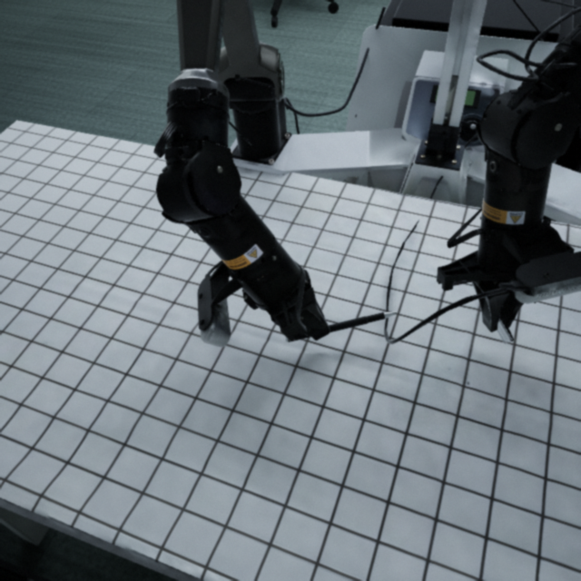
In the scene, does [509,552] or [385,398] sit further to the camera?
[385,398]

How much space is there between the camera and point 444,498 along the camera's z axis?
1.742ft

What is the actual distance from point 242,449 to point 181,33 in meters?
0.419

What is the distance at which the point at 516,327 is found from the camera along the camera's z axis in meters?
0.661

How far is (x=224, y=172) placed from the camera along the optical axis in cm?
48.6

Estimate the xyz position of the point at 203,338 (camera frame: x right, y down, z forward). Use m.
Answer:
(-0.088, 0.048, 0.545)

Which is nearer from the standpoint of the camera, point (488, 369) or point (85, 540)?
point (85, 540)

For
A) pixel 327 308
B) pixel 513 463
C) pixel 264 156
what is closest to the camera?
pixel 513 463

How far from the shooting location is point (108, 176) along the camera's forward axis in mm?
899

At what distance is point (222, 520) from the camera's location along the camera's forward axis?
525mm

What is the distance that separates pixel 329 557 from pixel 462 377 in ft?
0.817

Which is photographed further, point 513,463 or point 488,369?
point 488,369

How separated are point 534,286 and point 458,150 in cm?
46.0

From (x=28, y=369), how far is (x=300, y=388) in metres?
0.332

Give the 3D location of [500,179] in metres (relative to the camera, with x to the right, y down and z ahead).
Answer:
(0.194, -0.103, 0.497)

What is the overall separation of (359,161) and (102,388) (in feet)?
2.044

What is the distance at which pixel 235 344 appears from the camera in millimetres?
661

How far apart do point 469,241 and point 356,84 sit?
479 millimetres

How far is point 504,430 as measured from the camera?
0.574 meters

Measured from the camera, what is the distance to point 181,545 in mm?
508

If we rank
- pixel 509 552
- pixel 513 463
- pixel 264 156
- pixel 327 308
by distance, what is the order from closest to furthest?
pixel 509 552 → pixel 513 463 → pixel 327 308 → pixel 264 156

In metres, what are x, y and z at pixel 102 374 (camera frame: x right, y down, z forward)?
(-0.225, 0.100, 0.643)

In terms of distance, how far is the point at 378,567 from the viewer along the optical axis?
492 mm
